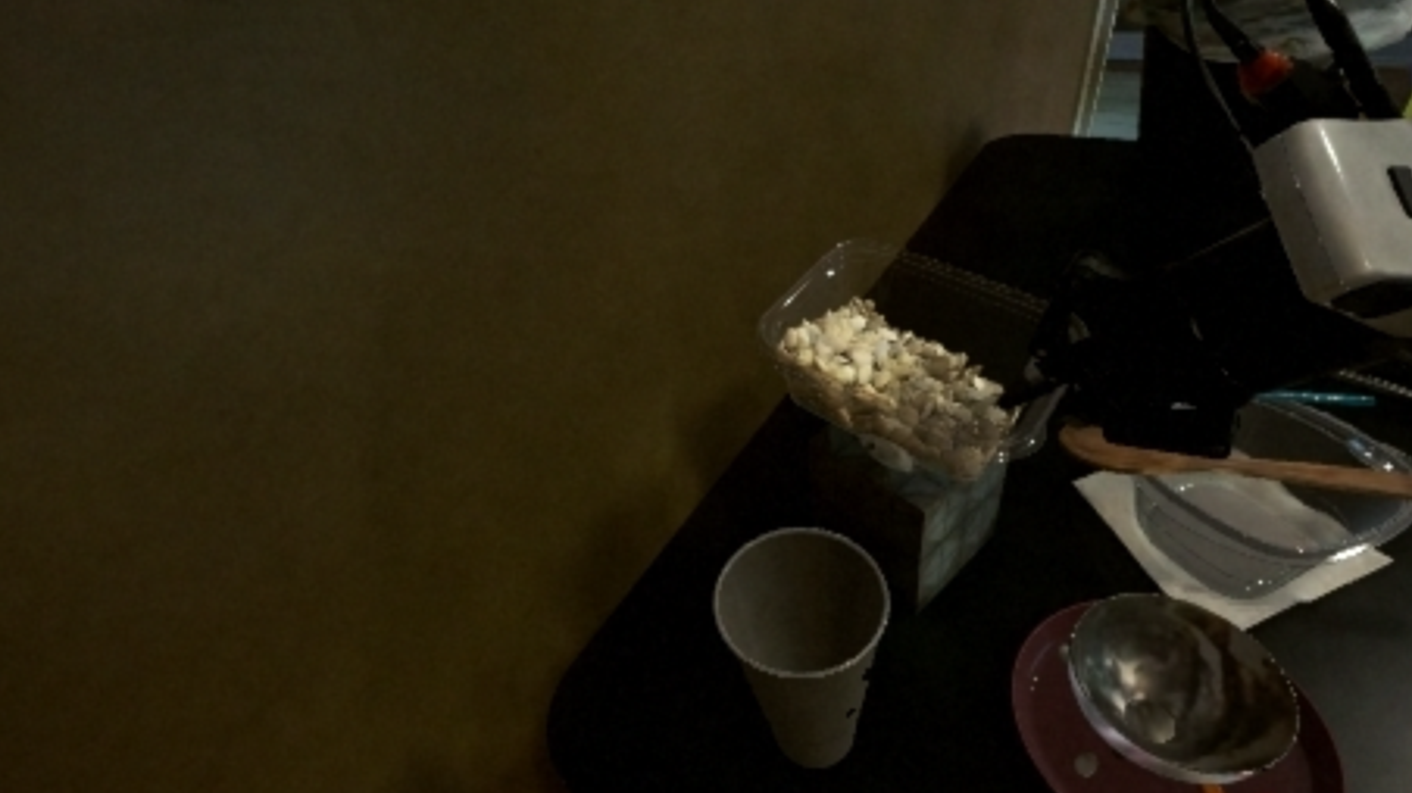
- the translucent cup - width: 9 centimeters
- the translucent cup actual length: 13 centimeters
